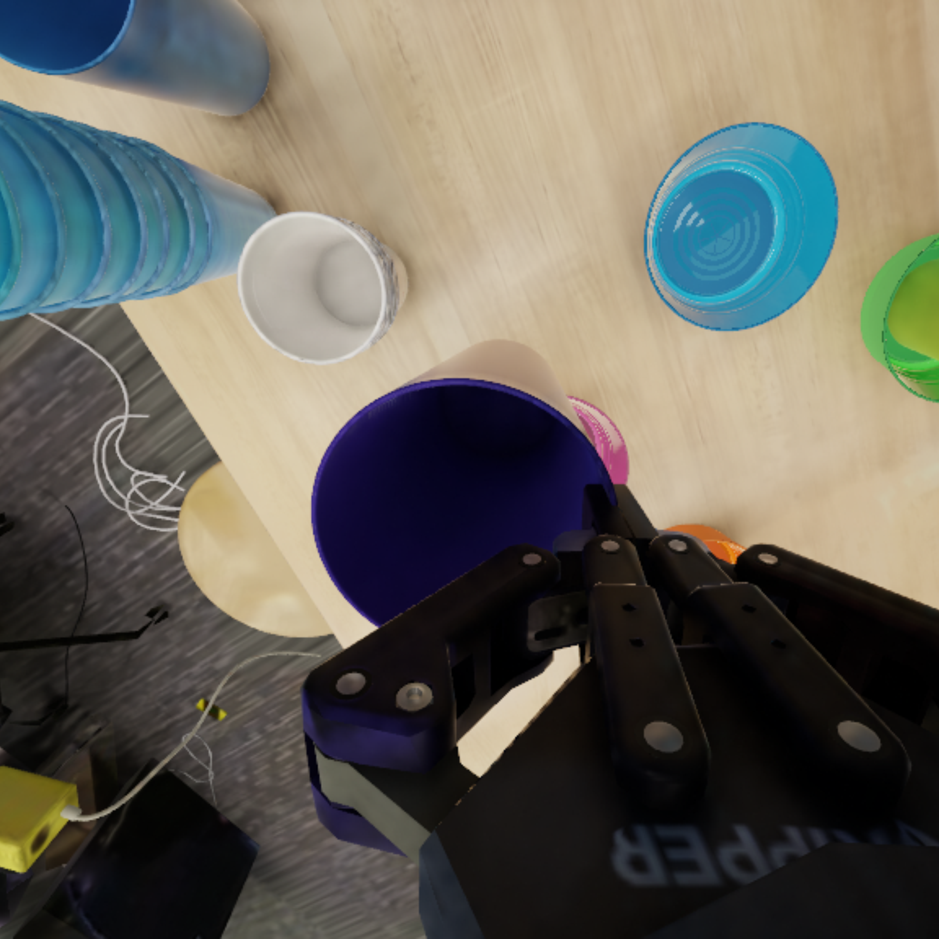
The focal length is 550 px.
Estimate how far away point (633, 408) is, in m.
0.437
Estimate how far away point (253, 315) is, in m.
0.300
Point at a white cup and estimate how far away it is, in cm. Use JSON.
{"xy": [343, 264], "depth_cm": 36.7}
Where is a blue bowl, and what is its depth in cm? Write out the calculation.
Pixel: (736, 250)
Opposite edges: (675, 161), (806, 292)
Apparent size = √((806 − 675)² + (292 − 161)²) = 185 px
True size ≈ 11.9 cm
Distance from the camera = focal length × true size / apparent size = 550 × 11.9 / 185 = 35.4 cm
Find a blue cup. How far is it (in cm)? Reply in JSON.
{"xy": [85, 217], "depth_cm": 20.5}
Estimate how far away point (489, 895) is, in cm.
5.8
